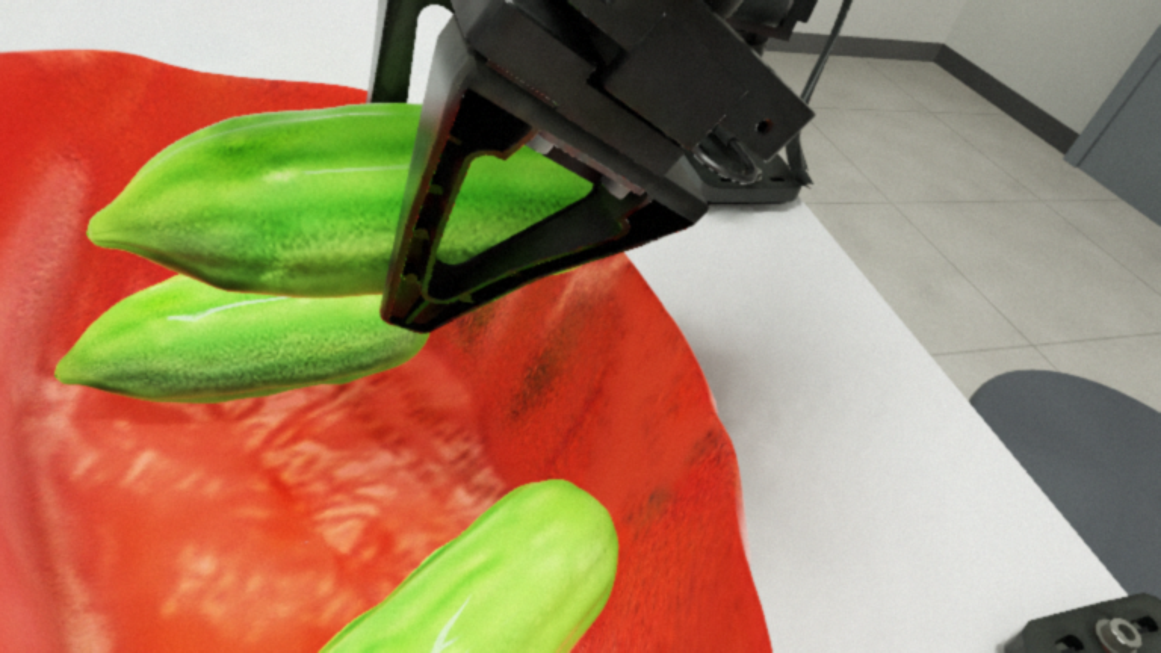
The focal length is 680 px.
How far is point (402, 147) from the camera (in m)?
0.156
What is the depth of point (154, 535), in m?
0.216
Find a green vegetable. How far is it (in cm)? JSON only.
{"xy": [319, 207], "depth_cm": 15.1}
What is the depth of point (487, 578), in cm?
17.5
